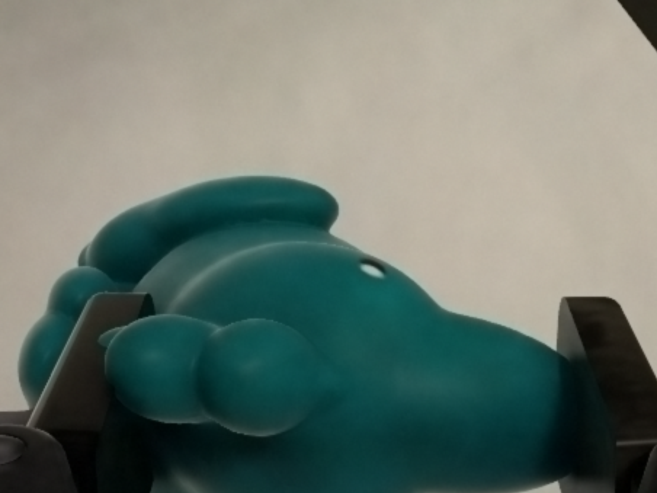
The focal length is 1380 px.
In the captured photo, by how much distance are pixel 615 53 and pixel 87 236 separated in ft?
0.45

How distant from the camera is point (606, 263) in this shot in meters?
0.34

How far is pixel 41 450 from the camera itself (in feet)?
0.39

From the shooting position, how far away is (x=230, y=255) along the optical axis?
0.16 metres

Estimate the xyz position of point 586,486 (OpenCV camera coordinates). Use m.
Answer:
(0.027, 0.025, 0.144)

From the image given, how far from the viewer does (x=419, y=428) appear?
0.14 metres

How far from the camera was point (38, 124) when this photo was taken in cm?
31.4

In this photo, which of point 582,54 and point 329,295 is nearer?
point 329,295

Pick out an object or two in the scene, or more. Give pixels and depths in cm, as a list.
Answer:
- teal toy animal [242,402]: 13.3 cm

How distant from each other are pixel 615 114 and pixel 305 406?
0.22 metres

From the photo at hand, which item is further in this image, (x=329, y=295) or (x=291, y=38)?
(x=291, y=38)

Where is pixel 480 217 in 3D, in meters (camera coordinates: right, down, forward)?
(0.037, -0.007, 0.333)

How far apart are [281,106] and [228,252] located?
0.17m

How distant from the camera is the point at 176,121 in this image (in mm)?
320

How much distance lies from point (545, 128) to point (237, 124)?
0.08 meters

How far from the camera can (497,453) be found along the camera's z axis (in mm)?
145

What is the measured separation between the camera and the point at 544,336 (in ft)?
1.09
